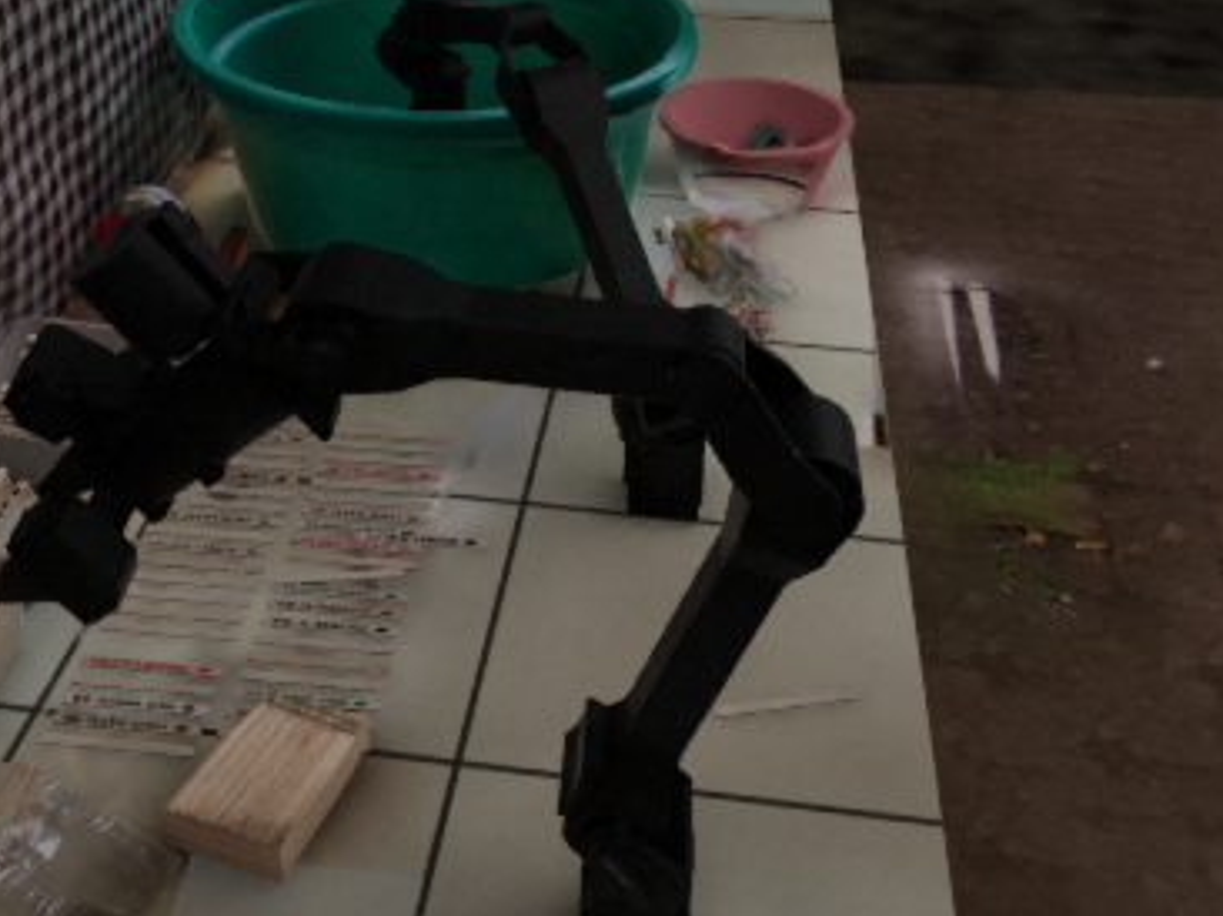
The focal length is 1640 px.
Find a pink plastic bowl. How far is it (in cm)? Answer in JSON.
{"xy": [786, 142], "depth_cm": 199.9}
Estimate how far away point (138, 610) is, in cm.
130.7
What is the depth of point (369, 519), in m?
1.41
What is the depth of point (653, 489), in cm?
140.6
